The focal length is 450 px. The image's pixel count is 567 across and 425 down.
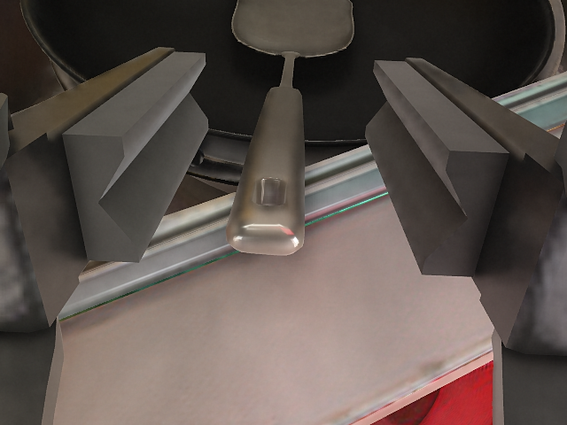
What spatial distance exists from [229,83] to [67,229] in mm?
302

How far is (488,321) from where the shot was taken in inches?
5.04

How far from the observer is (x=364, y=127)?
0.309 metres

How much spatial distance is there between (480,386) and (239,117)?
0.515 meters

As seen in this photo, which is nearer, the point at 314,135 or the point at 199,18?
the point at 314,135

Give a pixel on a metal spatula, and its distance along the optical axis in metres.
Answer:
(261,214), 0.113 metres

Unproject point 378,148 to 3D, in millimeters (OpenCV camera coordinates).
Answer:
(21, -14, 102)

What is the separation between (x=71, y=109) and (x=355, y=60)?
0.337 meters

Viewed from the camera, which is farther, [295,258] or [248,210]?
[295,258]

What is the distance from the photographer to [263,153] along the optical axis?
14.9 cm

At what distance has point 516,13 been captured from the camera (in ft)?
1.017

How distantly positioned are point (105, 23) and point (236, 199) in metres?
0.267

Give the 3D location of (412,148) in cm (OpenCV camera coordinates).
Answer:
(2.5, -1.2, 8.8)

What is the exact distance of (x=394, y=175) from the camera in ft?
0.288

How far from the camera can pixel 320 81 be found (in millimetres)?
355

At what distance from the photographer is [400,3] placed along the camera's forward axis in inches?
15.24

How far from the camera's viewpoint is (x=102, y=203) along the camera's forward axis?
6.2 centimetres
